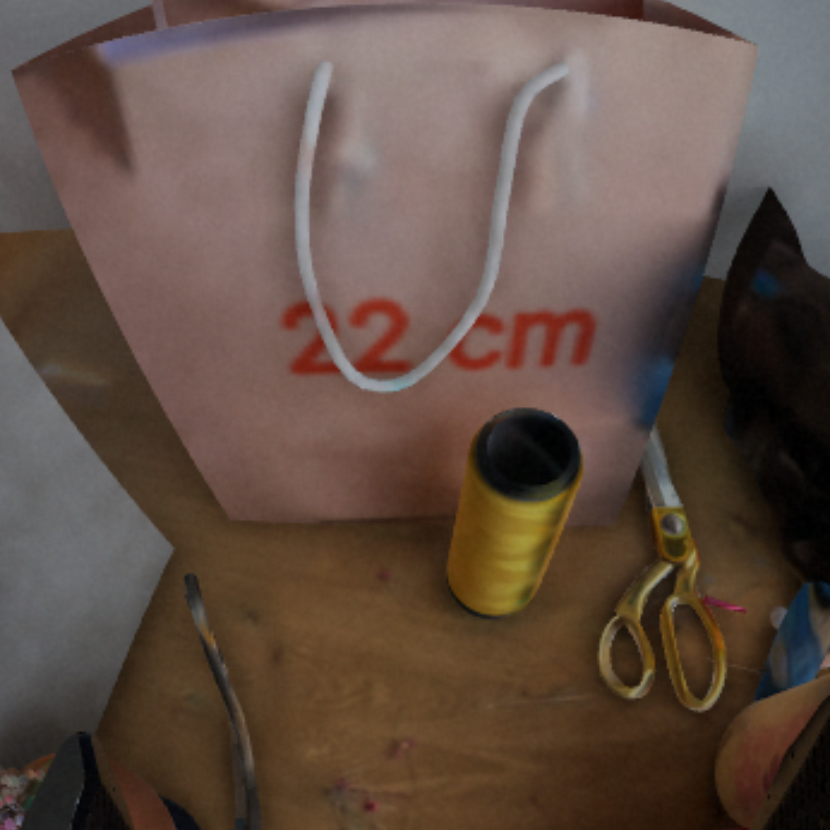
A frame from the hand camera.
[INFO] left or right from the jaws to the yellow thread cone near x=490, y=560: right
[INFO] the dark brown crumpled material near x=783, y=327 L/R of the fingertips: right
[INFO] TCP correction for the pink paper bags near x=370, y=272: left 1 inch / up 3 inches
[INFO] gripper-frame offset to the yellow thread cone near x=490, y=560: right 1 inch, then down 2 inches, then forward 5 inches
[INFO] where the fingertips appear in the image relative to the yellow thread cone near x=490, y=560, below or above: below
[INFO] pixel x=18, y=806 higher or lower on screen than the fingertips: lower
